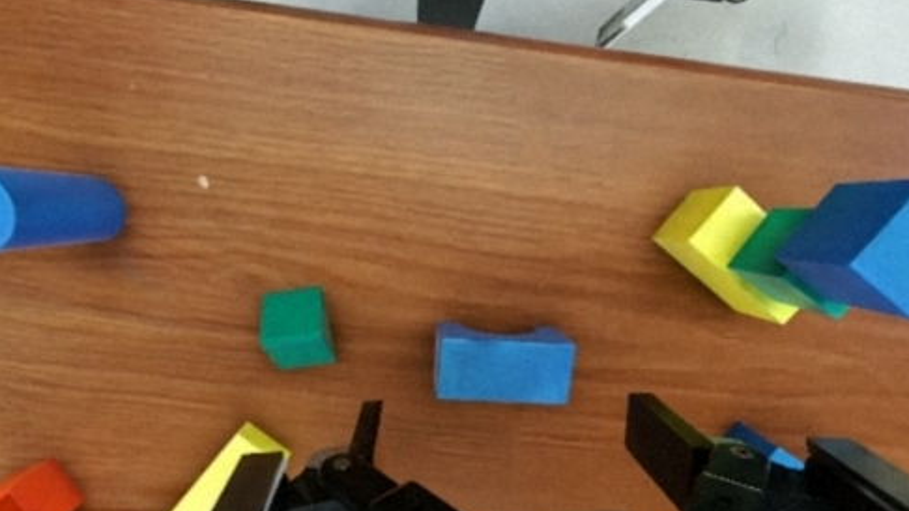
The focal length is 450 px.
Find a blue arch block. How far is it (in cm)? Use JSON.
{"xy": [548, 369], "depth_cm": 20.0}
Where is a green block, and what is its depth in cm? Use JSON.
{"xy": [294, 313], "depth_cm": 21.1}
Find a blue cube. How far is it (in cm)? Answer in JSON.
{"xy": [853, 249], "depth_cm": 13.1}
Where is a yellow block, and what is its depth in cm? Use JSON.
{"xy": [694, 236], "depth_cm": 18.5}
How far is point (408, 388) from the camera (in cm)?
23.4
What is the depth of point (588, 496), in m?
0.251
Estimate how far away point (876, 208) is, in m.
0.132
